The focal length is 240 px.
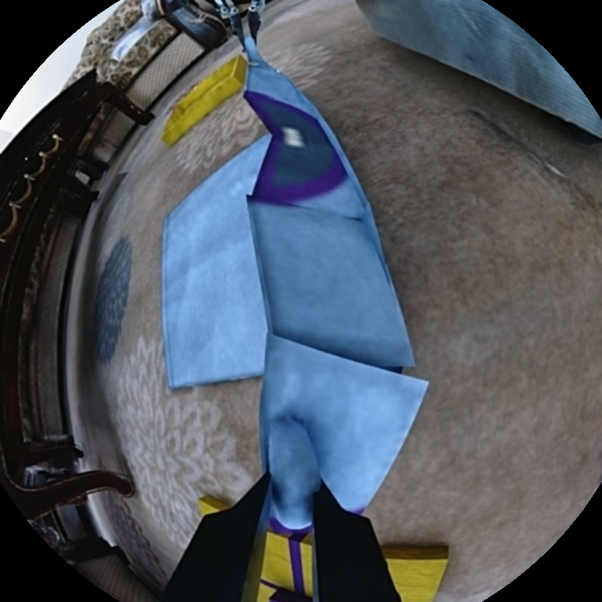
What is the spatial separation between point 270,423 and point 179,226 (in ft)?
1.303

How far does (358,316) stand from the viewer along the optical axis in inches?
3.67

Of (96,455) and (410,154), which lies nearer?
(410,154)

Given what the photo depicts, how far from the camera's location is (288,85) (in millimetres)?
211

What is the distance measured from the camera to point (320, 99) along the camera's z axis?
0.902ft

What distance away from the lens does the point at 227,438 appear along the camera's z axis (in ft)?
0.795

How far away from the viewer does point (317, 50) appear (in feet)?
1.057

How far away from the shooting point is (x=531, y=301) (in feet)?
0.419

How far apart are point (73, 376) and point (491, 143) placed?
159.5 cm

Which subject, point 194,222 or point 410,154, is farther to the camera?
point 194,222

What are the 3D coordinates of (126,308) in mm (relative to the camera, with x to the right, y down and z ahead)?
(-390, 17, 444)

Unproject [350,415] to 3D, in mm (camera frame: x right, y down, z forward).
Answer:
(16, 37, 72)

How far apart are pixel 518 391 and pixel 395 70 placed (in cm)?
42.0

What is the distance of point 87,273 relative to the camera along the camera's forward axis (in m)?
0.820

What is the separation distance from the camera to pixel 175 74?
36.56 inches

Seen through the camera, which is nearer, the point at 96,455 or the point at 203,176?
the point at 203,176

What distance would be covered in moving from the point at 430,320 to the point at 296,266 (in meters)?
0.127
